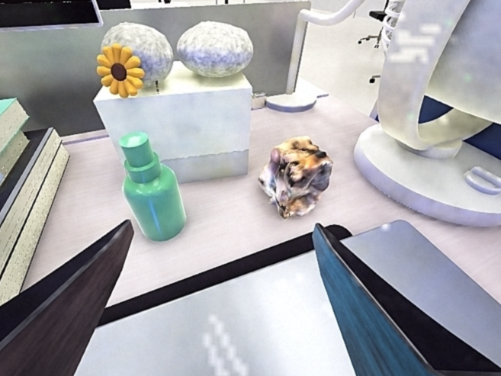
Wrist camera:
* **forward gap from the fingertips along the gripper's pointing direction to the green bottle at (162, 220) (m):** 0.07
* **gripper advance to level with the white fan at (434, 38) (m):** 0.12
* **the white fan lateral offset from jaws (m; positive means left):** -0.16
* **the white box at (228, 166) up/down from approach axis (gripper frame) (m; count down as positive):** 0.06
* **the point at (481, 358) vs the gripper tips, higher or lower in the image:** lower
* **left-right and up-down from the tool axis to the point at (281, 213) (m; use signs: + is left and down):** (-0.06, 0.09)
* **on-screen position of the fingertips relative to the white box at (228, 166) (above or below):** below
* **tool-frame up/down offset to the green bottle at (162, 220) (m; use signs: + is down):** 0.06
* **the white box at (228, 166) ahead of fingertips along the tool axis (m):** 0.17
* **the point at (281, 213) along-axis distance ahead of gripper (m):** 0.11
